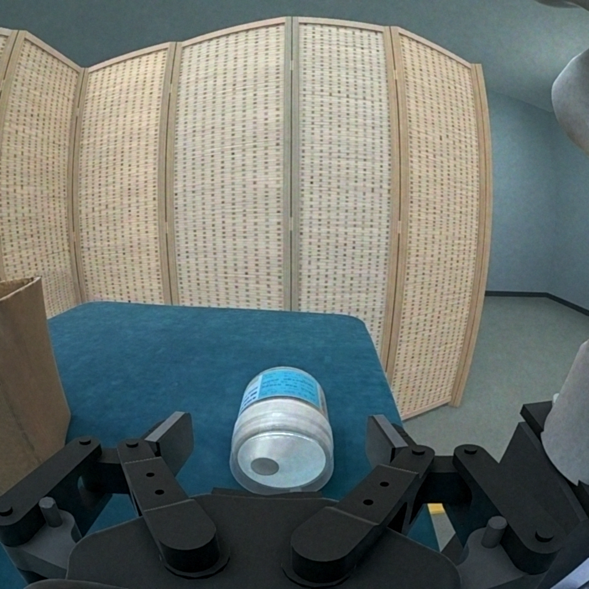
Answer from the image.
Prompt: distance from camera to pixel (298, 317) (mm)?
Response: 557

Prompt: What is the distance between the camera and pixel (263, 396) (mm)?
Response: 193

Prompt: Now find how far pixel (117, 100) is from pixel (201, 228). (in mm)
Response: 727

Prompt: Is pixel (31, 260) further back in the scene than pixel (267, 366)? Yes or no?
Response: Yes.

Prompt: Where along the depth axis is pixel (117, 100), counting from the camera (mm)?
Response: 890

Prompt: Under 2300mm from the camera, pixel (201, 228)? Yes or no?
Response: Yes.

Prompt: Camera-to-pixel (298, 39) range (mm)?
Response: 770

